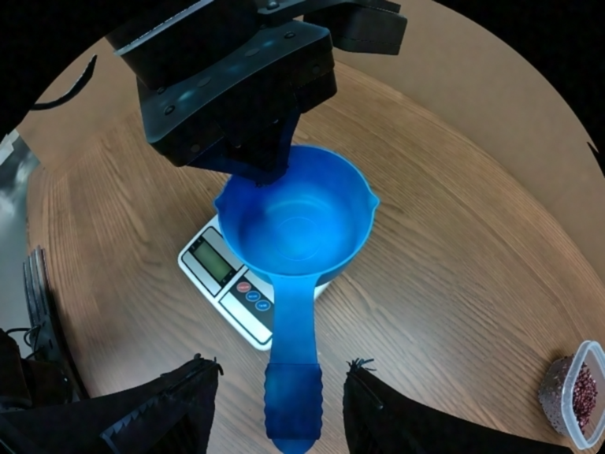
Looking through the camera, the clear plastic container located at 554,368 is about 191 mm away.
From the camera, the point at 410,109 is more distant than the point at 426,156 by 60 mm.
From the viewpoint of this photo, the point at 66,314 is 248 mm away.
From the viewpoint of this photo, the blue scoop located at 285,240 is 179 mm away.
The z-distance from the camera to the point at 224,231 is 134 mm.
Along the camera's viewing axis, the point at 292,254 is 174 mm out.
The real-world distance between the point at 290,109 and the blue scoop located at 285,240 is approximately 112 mm.
